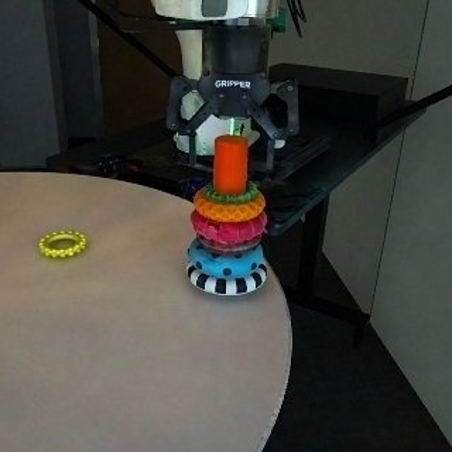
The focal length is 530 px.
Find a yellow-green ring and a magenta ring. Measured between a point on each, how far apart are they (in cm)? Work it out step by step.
Yellow-green ring: pixel (74, 249), depth: about 76.2 cm
Magenta ring: pixel (233, 230), depth: about 63.0 cm
Gap in the image plane: about 22.4 cm
Depth gap = 76.2 - 63.0 = 13.2 cm
Straight-line distance = sqrt(gap in the image plane^2 + depth gap^2) = sqrt(22.4^2 + 13.2^2) = 26.0 cm
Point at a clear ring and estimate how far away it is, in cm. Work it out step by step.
Position in the image: (242, 249)
Edges: (199, 244), (258, 245)
Size in the image = sqrt((258 - 199)^2 + (245 - 244)^2) = 59 px
Physical size: about 7.3 cm
Distance from the camera = focal length * physical size / size in the image = 530 * 7.3 / 59 = 65.6 cm
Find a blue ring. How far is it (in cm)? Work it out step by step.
Position in the image: (205, 259)
Edges: (189, 256), (259, 263)
Size in the image = sqrt((259 - 189)^2 + (263 - 256)^2) = 70 px
Physical size: about 8.9 cm
Distance from the camera = focal length * physical size / size in the image = 530 * 8.9 / 70 = 67.4 cm
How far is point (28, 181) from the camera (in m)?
1.019
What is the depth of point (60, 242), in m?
0.800
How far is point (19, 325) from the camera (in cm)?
61.6
